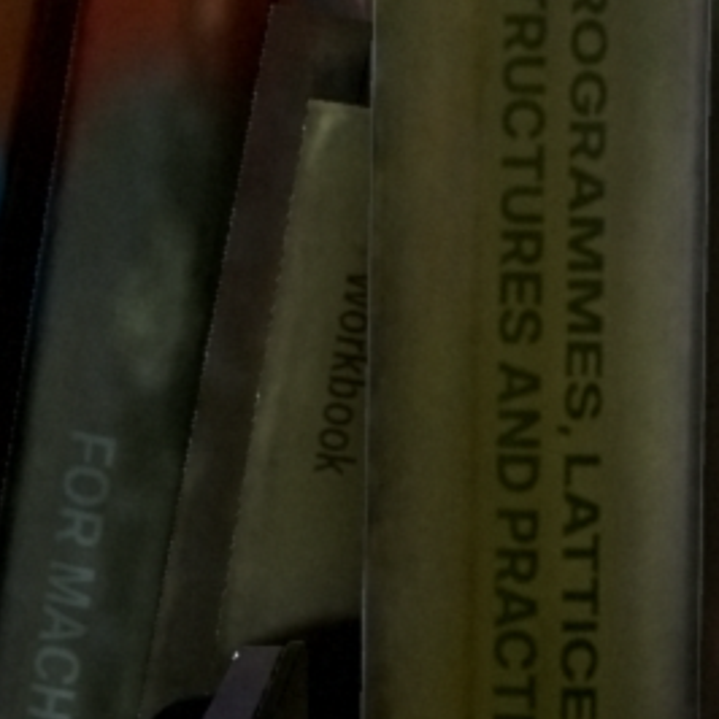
(1) How far is the olive brown book @ <482, 358> to the spot at <131, 514>? A rough figure will do.
Solution: The straight-line distance between the olive brown book @ <482, 358> and the spot at <131, 514> is 8 cm.
(2) what is distance of the olive brown book @ <482, 358> to the camera
A rough figure will do.
Solution: Relative to the camera, the olive brown book @ <482, 358> sits at a depth of 10 cm.
(3) Length of the straight line joining the spot at <644, 122> and the spot at <206, 677>? A rough figure will do.
Solution: The 3D distance between the spot at <644, 122> and the spot at <206, 677> comes to 10 cm.
(4) Which of these two is further from the camera: the spot at <131, 514>, the spot at <566, 433>?
Solution: Comparing the spot at <566, 433> and the spot at <131, 514>, the more distant object is the spot at <131, 514>.
